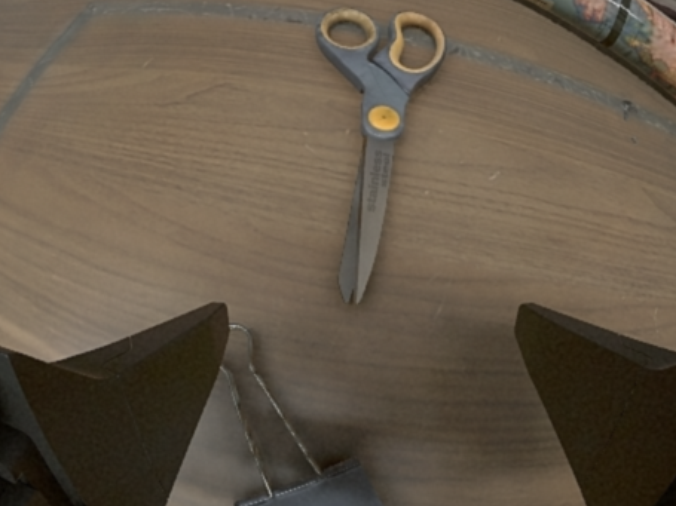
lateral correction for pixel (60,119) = left
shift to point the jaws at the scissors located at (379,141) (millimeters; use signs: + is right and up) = (7, 46)
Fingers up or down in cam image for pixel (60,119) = up
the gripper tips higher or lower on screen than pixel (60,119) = lower
